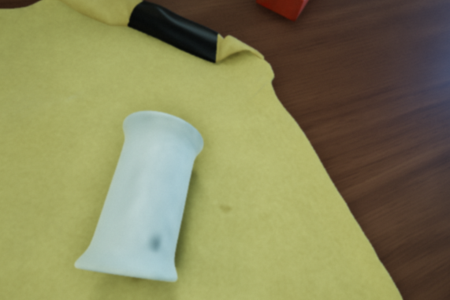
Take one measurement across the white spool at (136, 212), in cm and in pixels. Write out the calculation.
Physical size ≈ 4.9 cm
Opposite edges: (124, 276), (157, 111)
Size in pixels = √((157 − 124)² + (276 − 111)²) = 168 px
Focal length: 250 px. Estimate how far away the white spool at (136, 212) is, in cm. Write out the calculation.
Depth = focal length × physical size / size in pixels = 250 × 4.9 / 168 = 7.3 cm
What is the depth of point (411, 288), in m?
0.10
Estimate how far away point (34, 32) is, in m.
0.12
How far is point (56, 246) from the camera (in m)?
0.09
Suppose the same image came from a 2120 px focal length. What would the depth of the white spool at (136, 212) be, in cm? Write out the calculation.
Depth = focal length × physical size / size in pixels = 2120 × 4.9 / 168 = 61.8 cm
